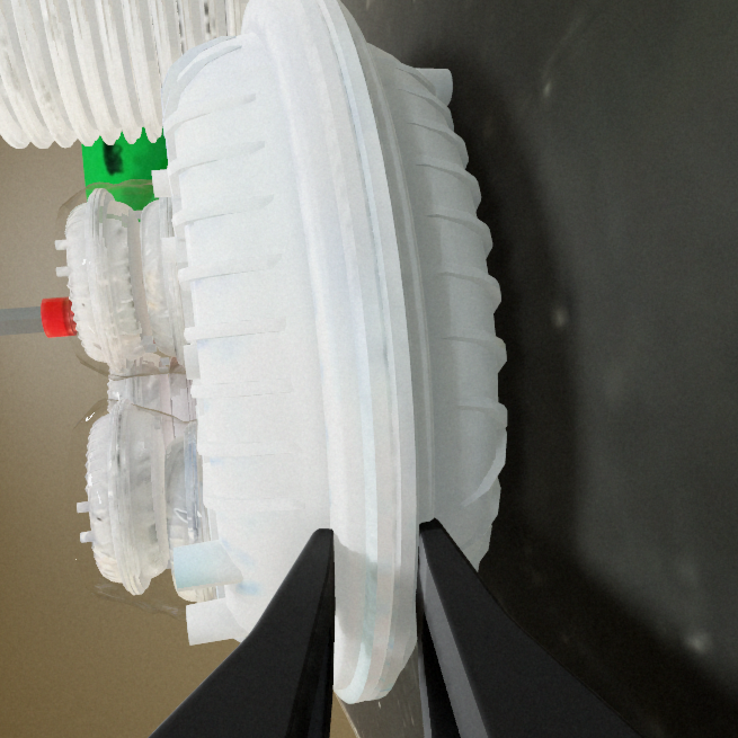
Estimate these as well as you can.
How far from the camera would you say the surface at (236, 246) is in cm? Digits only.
10.7
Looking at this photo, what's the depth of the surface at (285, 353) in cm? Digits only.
10.5
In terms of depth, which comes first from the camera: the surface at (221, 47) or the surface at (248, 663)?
surface at (248, 663)
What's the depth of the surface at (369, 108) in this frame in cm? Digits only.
10.3
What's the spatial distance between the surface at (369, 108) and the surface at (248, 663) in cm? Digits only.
7.7
